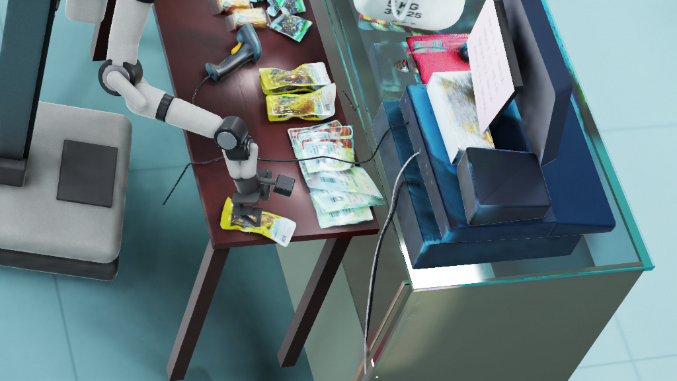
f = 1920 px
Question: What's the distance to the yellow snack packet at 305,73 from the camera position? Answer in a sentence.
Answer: The z-distance from the camera to the yellow snack packet at 305,73 is 4.78 m.

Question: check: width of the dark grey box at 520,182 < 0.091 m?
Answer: nope

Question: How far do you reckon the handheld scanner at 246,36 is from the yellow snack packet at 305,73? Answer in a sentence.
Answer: The distance separating the handheld scanner at 246,36 and the yellow snack packet at 305,73 is roughly 0.17 m.

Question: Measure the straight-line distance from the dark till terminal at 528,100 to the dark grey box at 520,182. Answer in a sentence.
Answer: Measured point to point, the dark till terminal at 528,100 and the dark grey box at 520,182 are 0.20 m apart.

